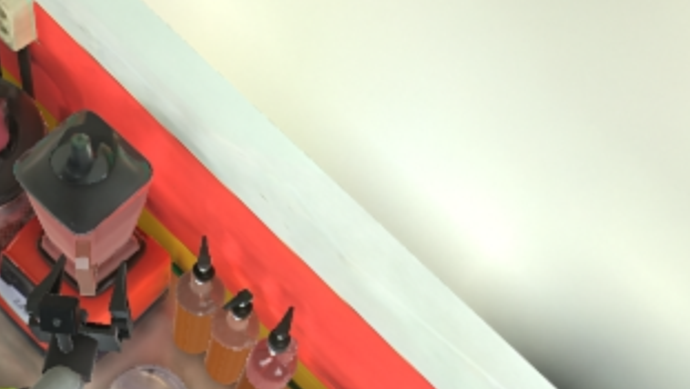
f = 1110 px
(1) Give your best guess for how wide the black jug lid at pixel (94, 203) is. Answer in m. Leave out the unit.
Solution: 0.13
